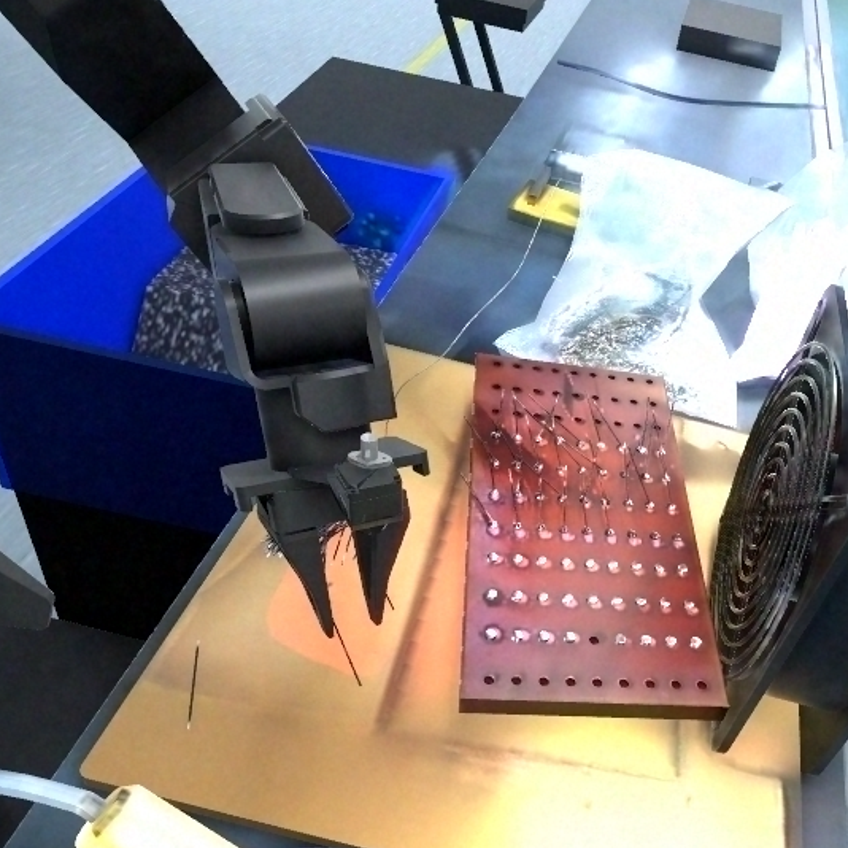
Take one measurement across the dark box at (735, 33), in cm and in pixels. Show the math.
True span: about 17.2 cm
Edge pixels: (683, 21), (781, 44)
Apparent span = sqrt((781 - 683)^2 + (44 - 21)^2) = 101 px
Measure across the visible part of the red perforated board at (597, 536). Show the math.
True span: about 14.9 cm
Edge pixels: (467, 535), (695, 537)
Apparent span = sqrt((695 - 467)^2 + (537 - 535)^2) = 228 px
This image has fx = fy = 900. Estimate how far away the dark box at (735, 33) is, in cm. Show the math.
Distance = focal length * true span / apparent span = 900 * 17.2 / 101 = 153.3 cm
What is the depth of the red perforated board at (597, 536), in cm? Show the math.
Distance = focal length * true span / apparent span = 900 * 14.9 / 228 = 58.8 cm
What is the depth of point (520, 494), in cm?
59.5
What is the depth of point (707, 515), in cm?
67.5
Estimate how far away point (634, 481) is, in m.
0.62
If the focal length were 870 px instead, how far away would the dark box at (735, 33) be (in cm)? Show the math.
Distance = focal length * true span / apparent span = 870 * 17.2 / 101 = 148.2 cm
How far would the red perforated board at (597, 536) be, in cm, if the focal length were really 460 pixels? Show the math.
Distance = focal length * true span / apparent span = 460 * 14.9 / 228 = 30.1 cm
